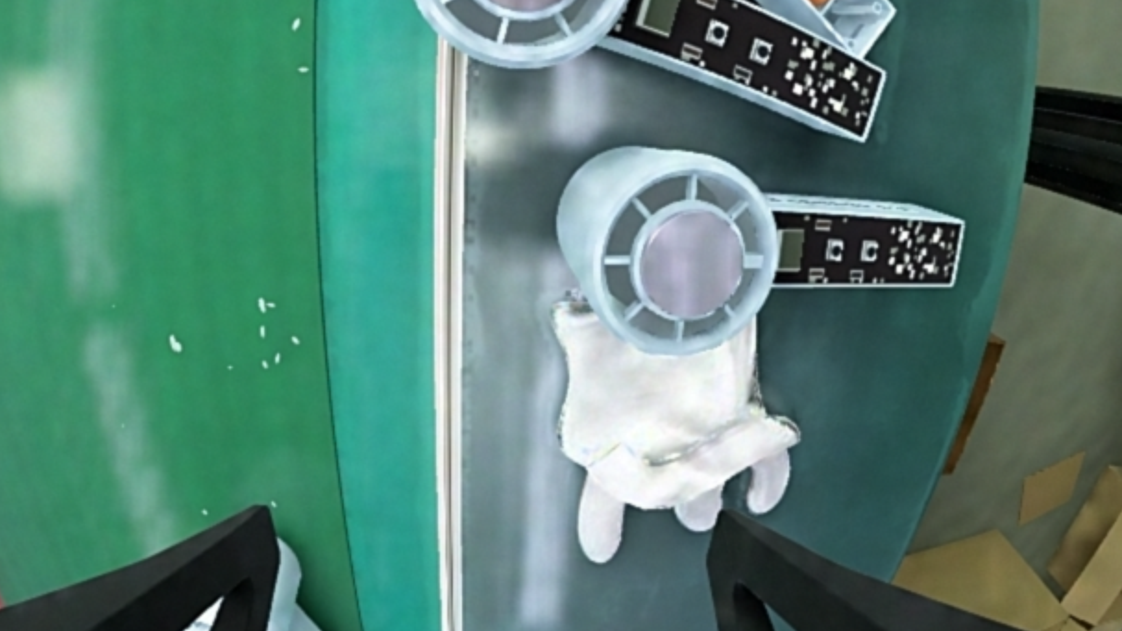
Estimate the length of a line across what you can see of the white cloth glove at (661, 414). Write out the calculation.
Actual size: about 8.4 cm
Endpoints: (556, 437), (759, 393)
Size in the image = sqrt((759 - 556)^2 + (437 - 393)^2) = 208 px
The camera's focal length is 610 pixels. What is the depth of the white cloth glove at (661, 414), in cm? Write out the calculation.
Depth = focal length * actual size / size in the image = 610 * 8.4 / 208 = 24.6 cm
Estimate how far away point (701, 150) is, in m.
0.208
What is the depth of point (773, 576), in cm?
8.3
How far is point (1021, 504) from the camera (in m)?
1.204
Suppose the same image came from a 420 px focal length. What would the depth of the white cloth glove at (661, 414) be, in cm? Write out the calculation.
Depth = focal length * actual size / size in the image = 420 * 8.4 / 208 = 17.0 cm
